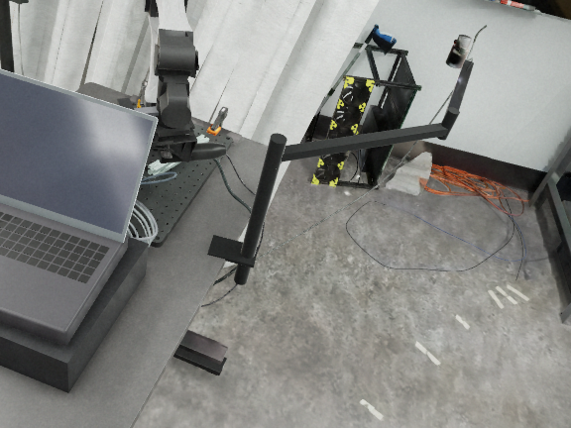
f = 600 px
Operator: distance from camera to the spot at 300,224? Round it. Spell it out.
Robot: Two hundred eighty-eight centimetres.
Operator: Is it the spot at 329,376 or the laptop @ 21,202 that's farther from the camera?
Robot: The spot at 329,376.
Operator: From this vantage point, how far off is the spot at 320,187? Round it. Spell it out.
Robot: Three hundred eleven centimetres.
